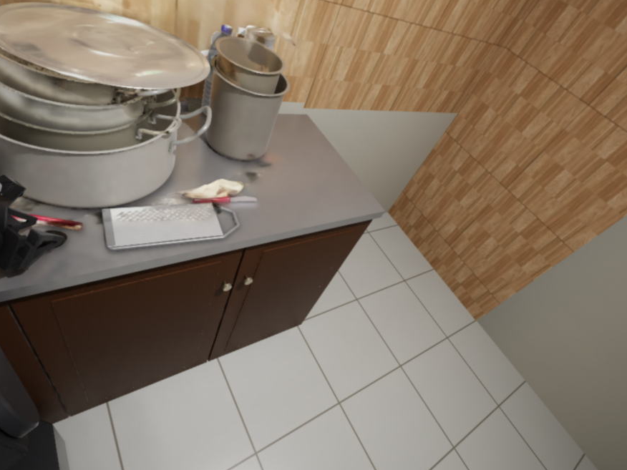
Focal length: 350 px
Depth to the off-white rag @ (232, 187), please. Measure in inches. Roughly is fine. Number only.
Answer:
36
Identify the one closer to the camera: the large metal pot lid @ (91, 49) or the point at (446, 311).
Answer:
large metal pot lid @ (91, 49)
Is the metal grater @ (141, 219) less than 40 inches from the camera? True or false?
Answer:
True
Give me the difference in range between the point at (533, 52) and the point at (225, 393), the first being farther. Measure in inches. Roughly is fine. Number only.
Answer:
10
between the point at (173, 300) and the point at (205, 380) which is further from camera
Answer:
point at (205, 380)
